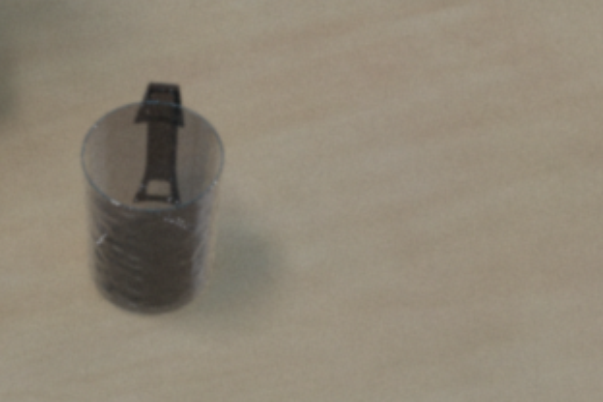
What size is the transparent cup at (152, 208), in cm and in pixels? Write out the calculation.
Real size: about 13.0 cm
Edges: (152, 81), (152, 314)
Size in the image = 314 - 81 = 233 px
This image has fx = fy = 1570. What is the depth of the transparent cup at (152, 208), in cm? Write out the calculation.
Distance from the camera = focal length * real size / size in the image = 1570 * 13.0 / 233 = 87.6 cm
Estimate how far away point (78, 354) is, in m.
0.867
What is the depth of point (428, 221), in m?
0.945
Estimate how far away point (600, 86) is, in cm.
103.2
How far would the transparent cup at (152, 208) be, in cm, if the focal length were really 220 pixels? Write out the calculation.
Distance from the camera = focal length * real size / size in the image = 220 * 13.0 / 233 = 12.3 cm
